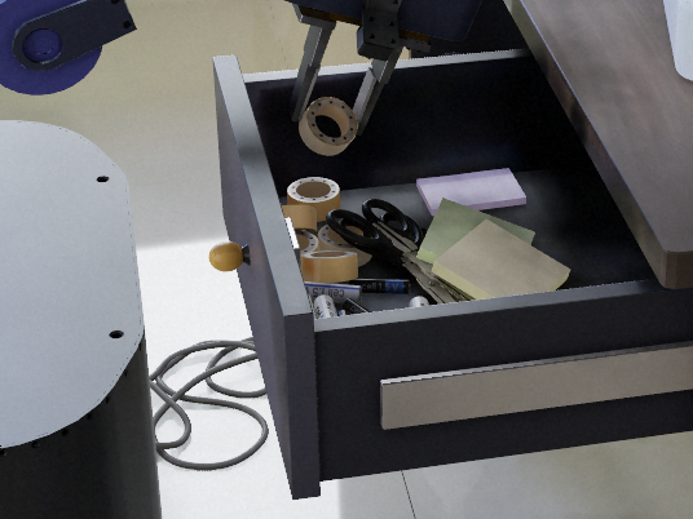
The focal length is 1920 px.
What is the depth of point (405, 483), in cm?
211.6
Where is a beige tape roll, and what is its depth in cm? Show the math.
Pixel: (309, 134)
Edge pixels: (307, 146), (349, 105)
Size in the image = sqrt((349 - 307)^2 + (146 - 105)^2) = 59 px
Physical size: about 4.5 cm
Depth = focal length * physical size / size in the image = 1920 * 4.5 / 59 = 146.4 cm
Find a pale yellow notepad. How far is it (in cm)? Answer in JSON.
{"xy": [520, 271], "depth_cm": 139.7}
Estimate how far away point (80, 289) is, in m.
1.696
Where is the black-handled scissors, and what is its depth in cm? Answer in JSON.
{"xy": [389, 240], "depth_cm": 141.3}
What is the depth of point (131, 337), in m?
1.632
